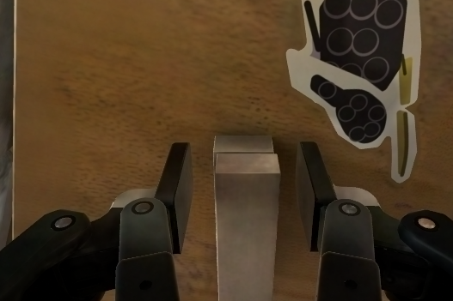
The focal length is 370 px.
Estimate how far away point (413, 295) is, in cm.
9.8
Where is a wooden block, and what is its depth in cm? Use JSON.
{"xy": [241, 145], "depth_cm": 15.4}
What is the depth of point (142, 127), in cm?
16.1
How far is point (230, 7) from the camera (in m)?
0.138
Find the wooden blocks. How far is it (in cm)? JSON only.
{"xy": [249, 190], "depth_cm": 14.0}
